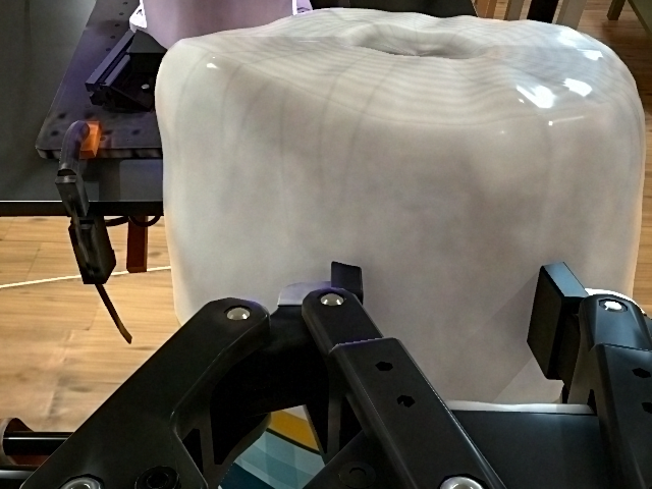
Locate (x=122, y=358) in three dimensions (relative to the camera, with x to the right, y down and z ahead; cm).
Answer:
(-52.7, 29.4, 159.8)

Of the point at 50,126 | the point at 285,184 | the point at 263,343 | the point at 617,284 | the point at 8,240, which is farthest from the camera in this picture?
the point at 8,240

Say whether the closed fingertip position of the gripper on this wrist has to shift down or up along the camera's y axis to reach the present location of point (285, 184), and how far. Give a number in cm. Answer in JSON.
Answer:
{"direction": "up", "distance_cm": 1.9}

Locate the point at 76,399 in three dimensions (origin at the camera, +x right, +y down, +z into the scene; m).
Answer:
(-0.613, 0.383, 1.519)

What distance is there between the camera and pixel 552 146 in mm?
135

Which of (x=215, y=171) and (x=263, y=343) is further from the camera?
(x=215, y=171)

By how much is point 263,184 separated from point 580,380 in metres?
0.081

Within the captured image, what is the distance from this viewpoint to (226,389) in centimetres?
12.1

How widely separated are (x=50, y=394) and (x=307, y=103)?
1.596 m

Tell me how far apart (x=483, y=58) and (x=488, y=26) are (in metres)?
0.056

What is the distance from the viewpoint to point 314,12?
0.757 feet

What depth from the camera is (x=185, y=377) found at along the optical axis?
0.330 feet

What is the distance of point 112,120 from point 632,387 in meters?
0.573

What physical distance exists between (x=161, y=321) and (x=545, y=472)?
166.7 centimetres

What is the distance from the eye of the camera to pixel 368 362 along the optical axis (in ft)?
0.323

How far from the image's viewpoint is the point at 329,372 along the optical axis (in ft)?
0.353

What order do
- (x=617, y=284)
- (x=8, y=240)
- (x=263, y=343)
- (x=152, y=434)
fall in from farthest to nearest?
1. (x=8, y=240)
2. (x=617, y=284)
3. (x=263, y=343)
4. (x=152, y=434)

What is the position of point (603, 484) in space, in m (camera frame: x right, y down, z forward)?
(0.038, 0.033, 0.085)

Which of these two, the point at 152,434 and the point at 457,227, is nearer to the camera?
the point at 152,434

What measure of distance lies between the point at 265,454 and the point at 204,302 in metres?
0.047

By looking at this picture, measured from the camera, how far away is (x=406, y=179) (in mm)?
131

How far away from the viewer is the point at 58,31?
0.718 meters

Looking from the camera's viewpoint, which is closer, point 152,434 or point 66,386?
point 152,434

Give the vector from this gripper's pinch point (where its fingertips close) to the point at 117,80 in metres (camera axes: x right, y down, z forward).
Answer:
(-0.232, -0.163, 0.425)

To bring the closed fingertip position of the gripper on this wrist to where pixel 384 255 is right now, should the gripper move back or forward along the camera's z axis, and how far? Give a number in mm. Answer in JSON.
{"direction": "back", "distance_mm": 32}

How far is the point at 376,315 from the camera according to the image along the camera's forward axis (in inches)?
5.84

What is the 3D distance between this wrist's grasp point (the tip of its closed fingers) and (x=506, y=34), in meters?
0.090
